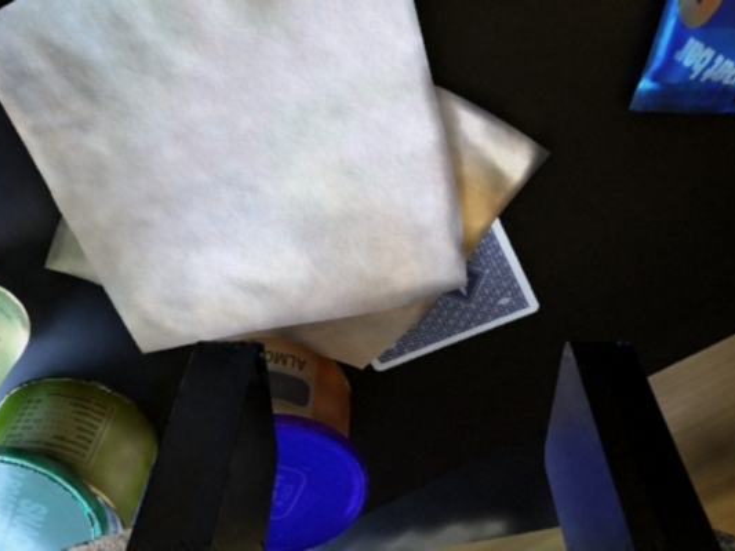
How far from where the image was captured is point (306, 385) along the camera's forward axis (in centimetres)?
33.8

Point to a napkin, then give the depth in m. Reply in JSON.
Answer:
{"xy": [506, 160], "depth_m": 0.304}

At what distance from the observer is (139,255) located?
1.079 ft

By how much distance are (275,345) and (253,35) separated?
0.147m

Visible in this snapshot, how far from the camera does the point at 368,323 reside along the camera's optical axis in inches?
13.80

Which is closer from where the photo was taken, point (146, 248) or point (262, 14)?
point (262, 14)

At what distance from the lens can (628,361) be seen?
7.8 cm

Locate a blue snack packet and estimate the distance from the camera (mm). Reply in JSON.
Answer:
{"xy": [719, 69], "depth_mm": 271}

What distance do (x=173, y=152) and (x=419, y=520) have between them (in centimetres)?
65.0

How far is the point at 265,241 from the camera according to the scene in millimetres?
323

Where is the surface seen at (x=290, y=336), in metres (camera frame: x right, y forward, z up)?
(-0.038, 0.356, -0.030)

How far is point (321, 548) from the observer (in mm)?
871

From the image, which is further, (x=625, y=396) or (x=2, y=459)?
(x=2, y=459)

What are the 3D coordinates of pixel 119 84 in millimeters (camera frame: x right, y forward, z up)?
(-97, 287, 75)

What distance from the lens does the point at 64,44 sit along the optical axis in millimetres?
281

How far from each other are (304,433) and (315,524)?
5.9 cm

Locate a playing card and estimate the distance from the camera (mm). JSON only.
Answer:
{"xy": [462, 309], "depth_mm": 348}

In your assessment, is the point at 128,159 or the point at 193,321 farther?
the point at 193,321

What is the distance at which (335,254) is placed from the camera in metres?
0.326

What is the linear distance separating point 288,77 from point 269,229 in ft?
0.226
